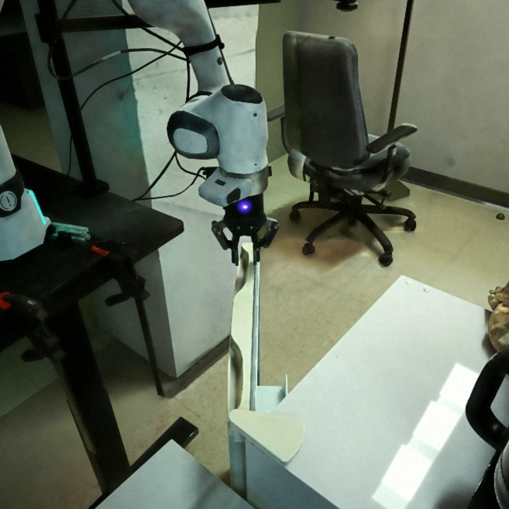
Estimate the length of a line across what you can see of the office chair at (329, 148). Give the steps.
Real span ≈ 57.3 cm
Opposite edges: (284, 148), (408, 150)
Span in pixels = √((408 - 284)² + (150 - 148)²) = 124 px
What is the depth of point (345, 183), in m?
2.070
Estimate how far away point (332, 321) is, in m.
2.067
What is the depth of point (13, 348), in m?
2.003
